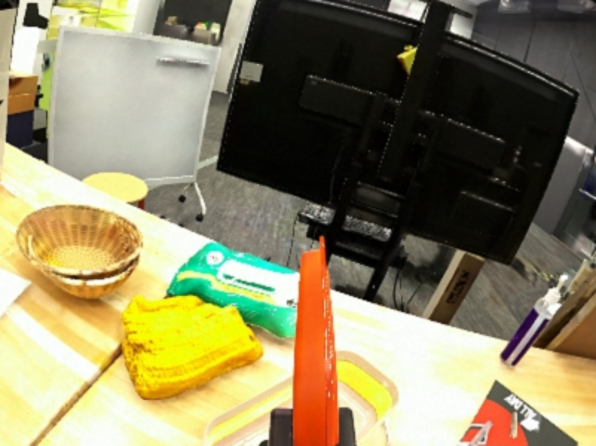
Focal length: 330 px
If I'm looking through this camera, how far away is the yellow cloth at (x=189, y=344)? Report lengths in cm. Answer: I'd say 36.6 cm.
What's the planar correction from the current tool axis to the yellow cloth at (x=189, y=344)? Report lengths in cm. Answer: Move the gripper 15.2 cm to the left and 17.7 cm down.
